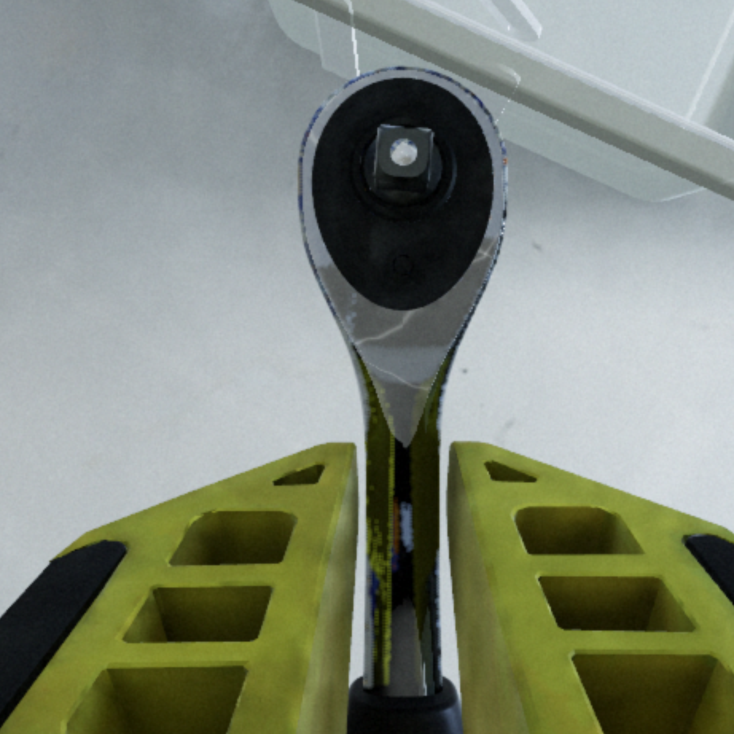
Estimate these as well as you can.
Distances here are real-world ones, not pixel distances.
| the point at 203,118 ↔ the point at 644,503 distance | 19 cm |
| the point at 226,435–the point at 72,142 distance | 10 cm |
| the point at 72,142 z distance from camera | 22 cm |
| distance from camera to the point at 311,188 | 9 cm |
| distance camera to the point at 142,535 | 7 cm |
